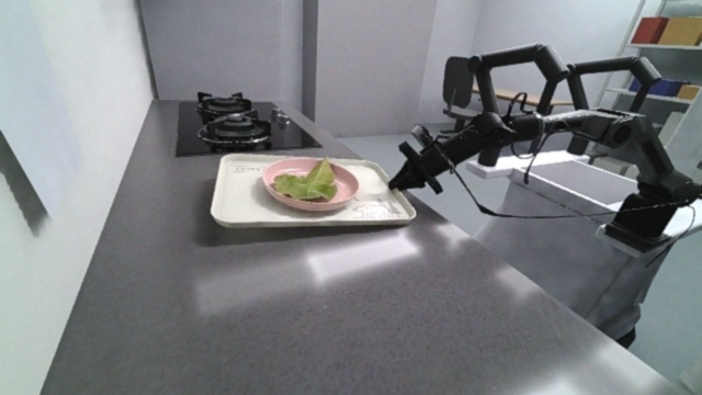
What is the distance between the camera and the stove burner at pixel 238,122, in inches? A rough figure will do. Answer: 38 in.
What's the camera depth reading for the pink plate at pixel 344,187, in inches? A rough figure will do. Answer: 26 in.
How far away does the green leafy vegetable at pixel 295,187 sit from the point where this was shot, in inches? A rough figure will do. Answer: 24 in.
